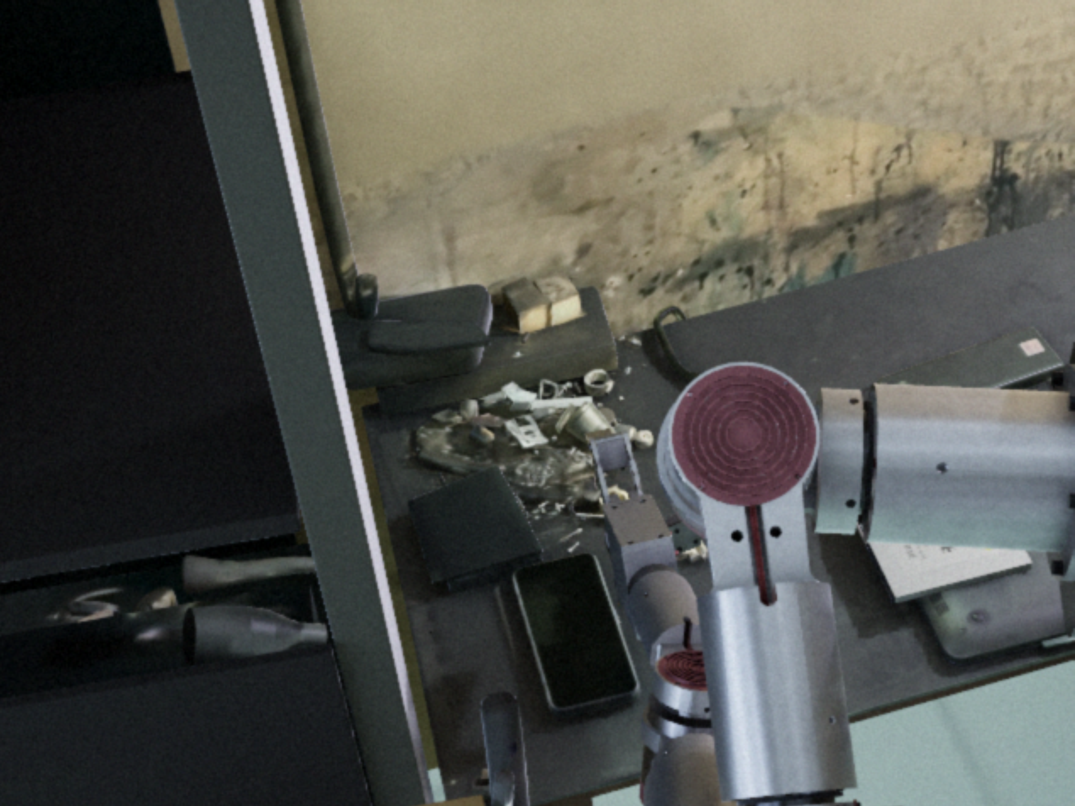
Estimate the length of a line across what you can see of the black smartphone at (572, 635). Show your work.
Real size ~ 8.0 cm
Opposite edges: (531, 648), (619, 622)
Size in the image = sqrt((619 - 531)**2 + (648 - 622)**2) = 92 px
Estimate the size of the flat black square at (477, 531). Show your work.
Real size ~ 10.1 cm
Opposite edges: (423, 553), (524, 513)
Size in the image = sqrt((524 - 423)**2 + (553 - 513)**2) = 109 px
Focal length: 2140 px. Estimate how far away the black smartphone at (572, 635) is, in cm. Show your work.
Distance from the camera = focal length * real size / size in the image = 2140 * 8.0 / 92 = 186.1 cm
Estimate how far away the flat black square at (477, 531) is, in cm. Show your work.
Distance from the camera = focal length * real size / size in the image = 2140 * 10.1 / 109 = 198.3 cm
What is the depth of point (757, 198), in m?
2.162
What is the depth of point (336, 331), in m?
2.108
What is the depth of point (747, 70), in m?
2.043
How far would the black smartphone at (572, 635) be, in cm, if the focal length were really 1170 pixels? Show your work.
Distance from the camera = focal length * real size / size in the image = 1170 * 8.0 / 92 = 101.7 cm
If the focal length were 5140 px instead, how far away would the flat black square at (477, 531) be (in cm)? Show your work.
Distance from the camera = focal length * real size / size in the image = 5140 * 10.1 / 109 = 476.3 cm
